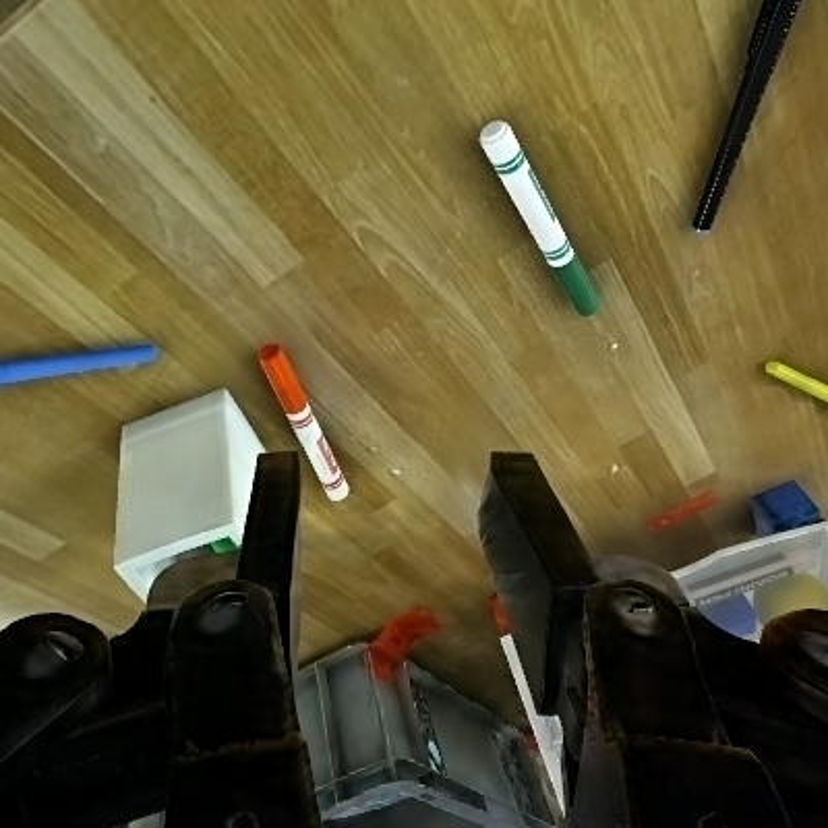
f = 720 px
in-plane offset from the tool axis to the black marker at (713, 195): right: 0.192 m / up: 0.010 m
lateral correction for the blue marker at (85, 359): left: 0.139 m
shift to point the jaws at point (326, 92): left: 0.012 m / up: 0.063 m
point (464, 280) distance from fingertips: 0.284 m
the black marker at (713, 195) camera range: 0.380 m
the blue marker at (85, 359) forward offset from the fingertips along the gripper's axis: 0.239 m
